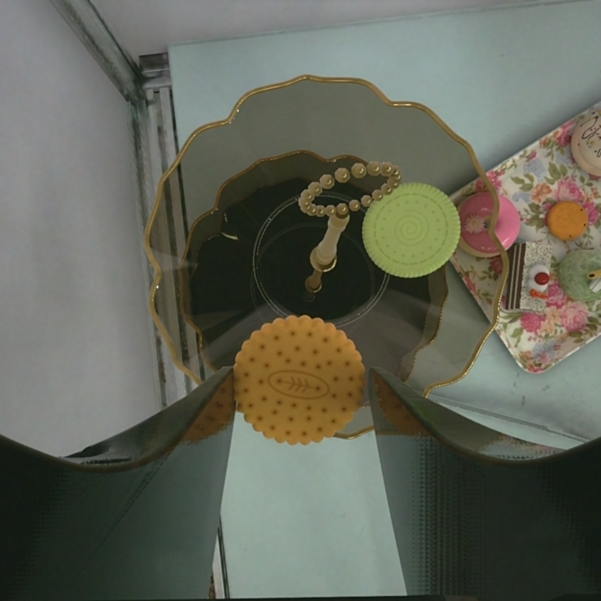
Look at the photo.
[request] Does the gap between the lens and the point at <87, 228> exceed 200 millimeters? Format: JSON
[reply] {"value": true}
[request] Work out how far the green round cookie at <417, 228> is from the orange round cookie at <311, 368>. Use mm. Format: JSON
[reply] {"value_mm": 97}
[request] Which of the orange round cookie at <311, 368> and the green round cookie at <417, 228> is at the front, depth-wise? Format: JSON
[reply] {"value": "orange round cookie"}
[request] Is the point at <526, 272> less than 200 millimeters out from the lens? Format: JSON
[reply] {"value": false}
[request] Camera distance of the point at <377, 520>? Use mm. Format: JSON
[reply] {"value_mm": 435}
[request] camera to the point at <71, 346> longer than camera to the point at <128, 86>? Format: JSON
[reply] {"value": false}
